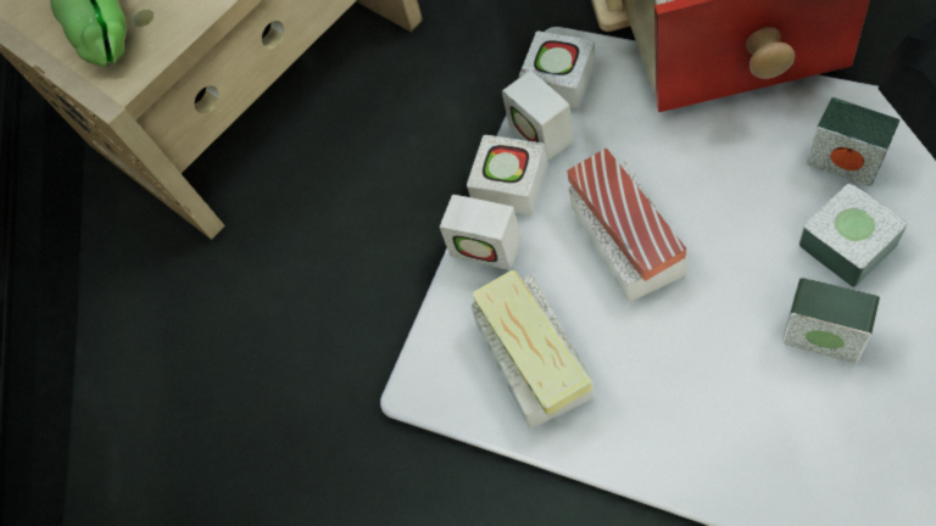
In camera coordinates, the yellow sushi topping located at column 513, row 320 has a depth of 48.7 cm.
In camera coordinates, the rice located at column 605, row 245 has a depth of 51.1 cm.
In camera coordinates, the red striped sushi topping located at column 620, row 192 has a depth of 51.1 cm.
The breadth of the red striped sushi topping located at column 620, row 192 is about 2.7 cm.
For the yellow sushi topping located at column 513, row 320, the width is 2.7 cm.
